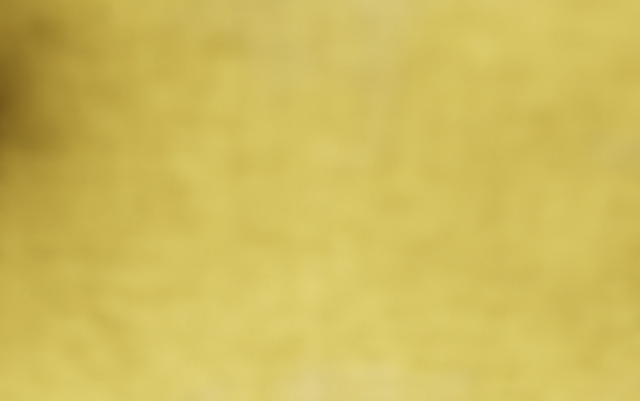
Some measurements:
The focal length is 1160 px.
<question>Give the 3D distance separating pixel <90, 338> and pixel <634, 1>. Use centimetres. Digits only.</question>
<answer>4.7</answer>
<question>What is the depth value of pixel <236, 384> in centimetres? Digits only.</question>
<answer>9.1</answer>
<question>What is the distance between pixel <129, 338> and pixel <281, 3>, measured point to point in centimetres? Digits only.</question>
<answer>3.0</answer>
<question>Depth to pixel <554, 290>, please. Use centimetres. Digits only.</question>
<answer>8.7</answer>
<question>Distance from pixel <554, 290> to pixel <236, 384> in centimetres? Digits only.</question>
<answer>2.6</answer>
